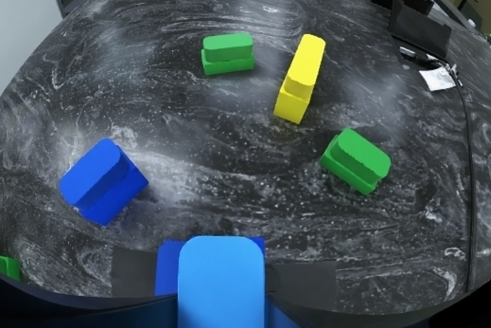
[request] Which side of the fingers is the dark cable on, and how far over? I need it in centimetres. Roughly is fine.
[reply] right: 30
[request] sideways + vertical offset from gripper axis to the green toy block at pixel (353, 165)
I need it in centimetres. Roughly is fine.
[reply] right: 11, then up: 2
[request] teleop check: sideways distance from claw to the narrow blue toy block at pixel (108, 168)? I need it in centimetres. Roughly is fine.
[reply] left: 9
